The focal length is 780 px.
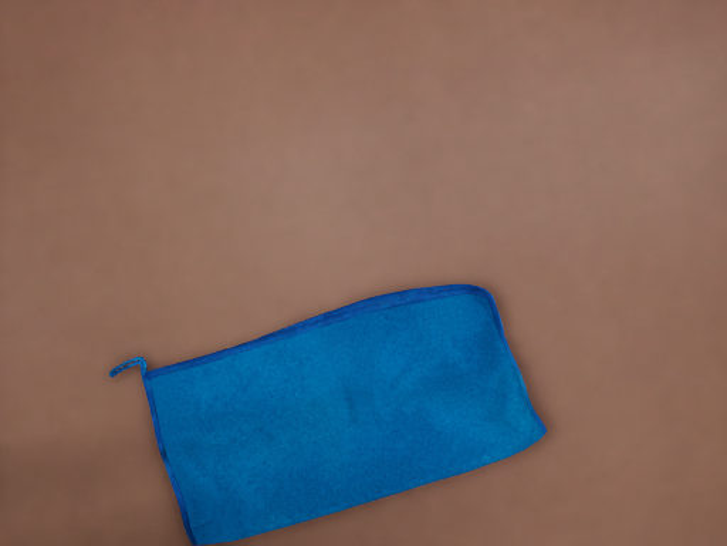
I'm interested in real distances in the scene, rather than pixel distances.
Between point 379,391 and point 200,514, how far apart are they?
0.175m

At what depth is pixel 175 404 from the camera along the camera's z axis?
2.061 feet

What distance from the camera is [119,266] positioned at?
2.073ft

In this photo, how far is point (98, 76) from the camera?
0.631 m

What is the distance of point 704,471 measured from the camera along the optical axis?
24.54 inches

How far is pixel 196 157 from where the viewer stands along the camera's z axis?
63.0 cm

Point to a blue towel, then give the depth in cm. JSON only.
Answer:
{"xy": [440, 415], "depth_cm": 62.2}

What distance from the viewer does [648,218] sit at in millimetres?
622

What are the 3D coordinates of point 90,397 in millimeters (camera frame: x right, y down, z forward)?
(-222, 101, 633)

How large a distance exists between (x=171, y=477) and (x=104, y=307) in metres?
0.147

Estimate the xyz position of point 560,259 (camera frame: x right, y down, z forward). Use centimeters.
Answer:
(15.7, -1.1, 62.4)

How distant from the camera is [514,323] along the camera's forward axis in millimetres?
625

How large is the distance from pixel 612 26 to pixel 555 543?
41.6cm

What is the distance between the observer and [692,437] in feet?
2.045

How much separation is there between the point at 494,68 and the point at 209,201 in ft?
0.829
